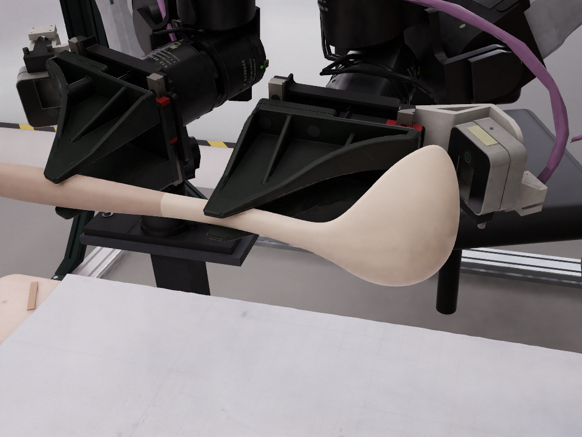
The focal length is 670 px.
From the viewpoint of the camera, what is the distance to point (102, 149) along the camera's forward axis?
0.39 metres

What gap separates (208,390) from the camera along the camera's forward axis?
0.64 m

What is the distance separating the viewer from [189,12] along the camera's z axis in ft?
1.51

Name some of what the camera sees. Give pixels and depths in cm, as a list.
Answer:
- beige ladle (407, 223): 32.8 cm

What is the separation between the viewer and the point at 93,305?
76.3 cm

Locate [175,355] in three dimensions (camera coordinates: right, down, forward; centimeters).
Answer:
(-11.8, 14.0, 68.5)

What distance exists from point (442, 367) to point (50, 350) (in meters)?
0.40

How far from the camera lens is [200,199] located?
370 millimetres

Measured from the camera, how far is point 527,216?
1.18 meters

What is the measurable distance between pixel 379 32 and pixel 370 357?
348 mm

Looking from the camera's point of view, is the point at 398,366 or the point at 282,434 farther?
the point at 398,366

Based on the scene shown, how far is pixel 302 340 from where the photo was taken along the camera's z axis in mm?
693

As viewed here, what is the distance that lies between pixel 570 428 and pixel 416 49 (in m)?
0.35

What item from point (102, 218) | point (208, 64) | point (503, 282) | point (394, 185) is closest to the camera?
point (394, 185)

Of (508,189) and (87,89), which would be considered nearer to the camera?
(508,189)

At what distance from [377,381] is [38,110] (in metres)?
0.39

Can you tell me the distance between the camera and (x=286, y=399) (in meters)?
0.63

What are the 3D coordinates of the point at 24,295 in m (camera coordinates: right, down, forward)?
(-0.324, 0.094, 0.817)
